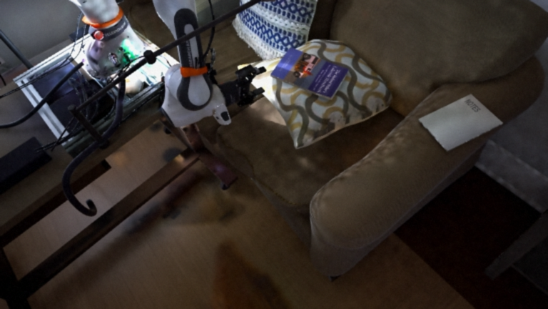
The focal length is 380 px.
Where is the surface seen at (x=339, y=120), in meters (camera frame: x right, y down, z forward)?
(0.221, -0.115, 1.286)

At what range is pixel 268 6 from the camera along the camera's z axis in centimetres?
154.5

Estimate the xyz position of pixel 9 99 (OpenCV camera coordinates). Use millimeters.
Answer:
(-999, -209, 1433)

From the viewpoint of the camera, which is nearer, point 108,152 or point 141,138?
point 108,152

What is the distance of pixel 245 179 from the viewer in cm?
195.2

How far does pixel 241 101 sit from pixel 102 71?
1.703 ft

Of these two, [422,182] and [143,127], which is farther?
[143,127]

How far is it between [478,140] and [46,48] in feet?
8.572

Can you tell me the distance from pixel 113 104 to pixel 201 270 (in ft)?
2.791

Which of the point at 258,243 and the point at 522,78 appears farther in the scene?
the point at 258,243

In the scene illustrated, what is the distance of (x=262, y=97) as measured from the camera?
5.362 ft

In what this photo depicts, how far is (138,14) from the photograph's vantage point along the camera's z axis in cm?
205.7

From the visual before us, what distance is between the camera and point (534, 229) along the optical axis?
1166 mm

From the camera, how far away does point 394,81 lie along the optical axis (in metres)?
1.376

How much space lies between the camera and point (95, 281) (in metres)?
1.758

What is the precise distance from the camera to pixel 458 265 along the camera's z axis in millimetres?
1581

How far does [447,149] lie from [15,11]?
2518mm
